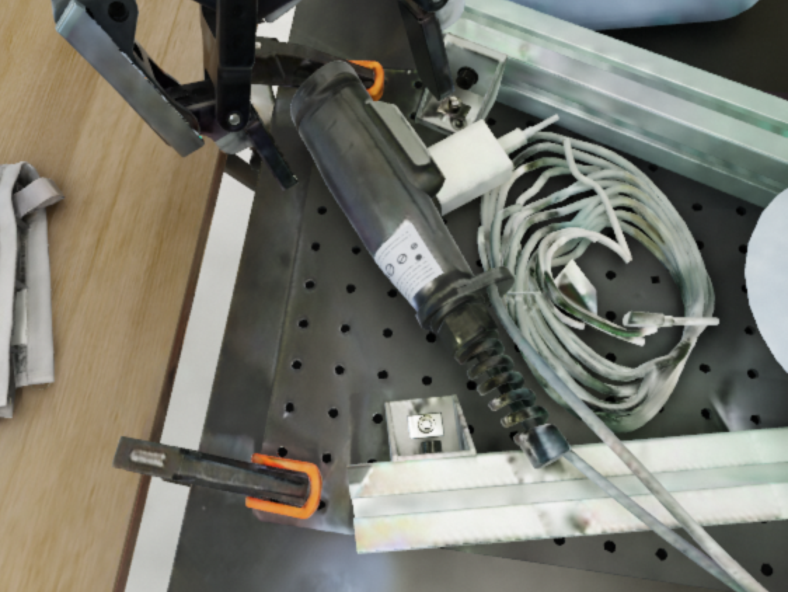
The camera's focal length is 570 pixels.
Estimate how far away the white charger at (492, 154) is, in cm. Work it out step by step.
Physical size ~ 4.0 cm
Edge pixels: (475, 122), (506, 180)
Size in the image = sqrt((506 - 475)**2 + (180 - 122)**2) = 66 px
Depth = focal length * physical size / size in the image = 570 * 4.0 / 66 = 34.5 cm
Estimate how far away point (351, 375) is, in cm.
32.9
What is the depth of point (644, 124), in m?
0.333
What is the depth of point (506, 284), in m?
0.290
